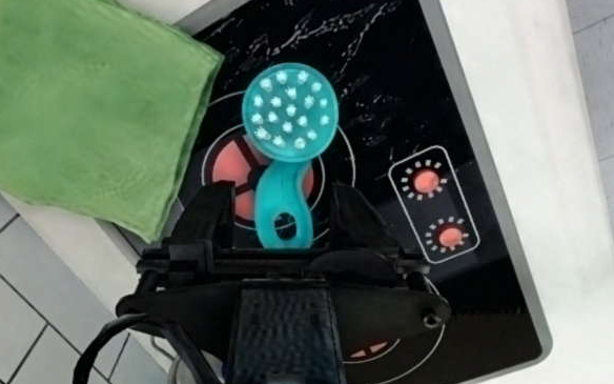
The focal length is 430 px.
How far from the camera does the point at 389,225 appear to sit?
0.752ft

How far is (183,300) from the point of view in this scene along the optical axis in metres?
0.128

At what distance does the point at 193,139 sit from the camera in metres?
0.197

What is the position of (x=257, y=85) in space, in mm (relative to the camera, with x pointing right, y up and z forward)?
(-22, 45, 179)

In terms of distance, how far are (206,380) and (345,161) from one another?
13.5 cm

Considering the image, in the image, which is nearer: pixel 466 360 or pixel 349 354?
pixel 349 354

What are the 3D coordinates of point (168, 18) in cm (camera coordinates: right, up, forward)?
(-6.0, 7.5, 17.8)

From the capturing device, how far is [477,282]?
0.250 m

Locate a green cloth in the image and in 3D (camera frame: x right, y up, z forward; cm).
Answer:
(80, 76), at (-9.8, 5.0, 17.7)

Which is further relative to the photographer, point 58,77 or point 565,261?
point 565,261

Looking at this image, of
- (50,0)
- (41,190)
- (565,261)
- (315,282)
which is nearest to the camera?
(315,282)

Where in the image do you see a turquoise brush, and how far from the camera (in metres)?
(295, 132), 0.183 metres

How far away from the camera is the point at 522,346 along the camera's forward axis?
0.276 metres

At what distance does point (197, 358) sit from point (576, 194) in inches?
8.44

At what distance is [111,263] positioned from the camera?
23.9cm

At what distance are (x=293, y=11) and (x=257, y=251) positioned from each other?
0.101 m

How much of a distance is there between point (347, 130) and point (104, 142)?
11.4 centimetres

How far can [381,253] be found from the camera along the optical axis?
14.3cm

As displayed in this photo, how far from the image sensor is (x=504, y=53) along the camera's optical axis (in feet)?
0.634
